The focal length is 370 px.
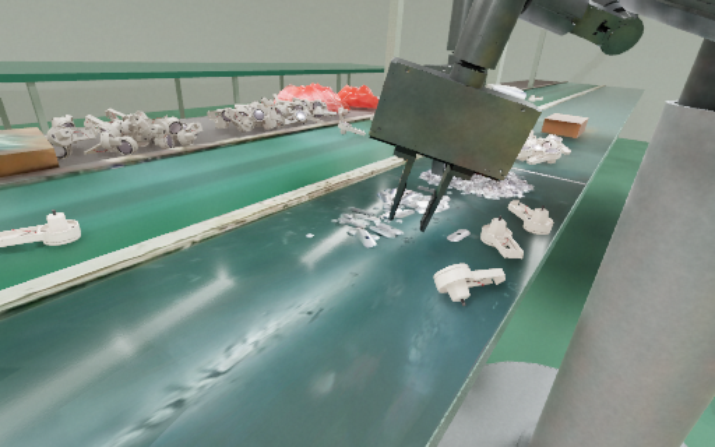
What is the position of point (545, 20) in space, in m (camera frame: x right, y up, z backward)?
(0.311, 0.337, -0.606)

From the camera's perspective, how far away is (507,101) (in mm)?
377

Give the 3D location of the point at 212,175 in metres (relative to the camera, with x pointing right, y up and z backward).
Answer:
(-0.312, 0.104, -0.789)

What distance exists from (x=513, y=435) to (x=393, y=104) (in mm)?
649

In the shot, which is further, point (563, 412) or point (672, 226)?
point (563, 412)

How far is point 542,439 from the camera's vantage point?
1.911 feet

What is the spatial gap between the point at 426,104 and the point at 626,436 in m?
0.486

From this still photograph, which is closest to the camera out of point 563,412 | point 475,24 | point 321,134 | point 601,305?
point 475,24

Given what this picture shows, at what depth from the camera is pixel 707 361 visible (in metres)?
0.395

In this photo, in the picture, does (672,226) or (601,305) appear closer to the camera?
(672,226)

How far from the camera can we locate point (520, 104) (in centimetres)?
37.6

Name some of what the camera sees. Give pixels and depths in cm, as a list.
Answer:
- brown cardboard box [559,126]: 140.2 cm
- white housing [531,221]: 60.7 cm

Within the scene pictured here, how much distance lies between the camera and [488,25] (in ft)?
1.138

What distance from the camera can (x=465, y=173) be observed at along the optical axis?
42.5 centimetres

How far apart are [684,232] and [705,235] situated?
16 mm

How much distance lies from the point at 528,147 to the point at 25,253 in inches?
42.67

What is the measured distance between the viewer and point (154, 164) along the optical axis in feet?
2.744

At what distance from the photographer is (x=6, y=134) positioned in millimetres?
807
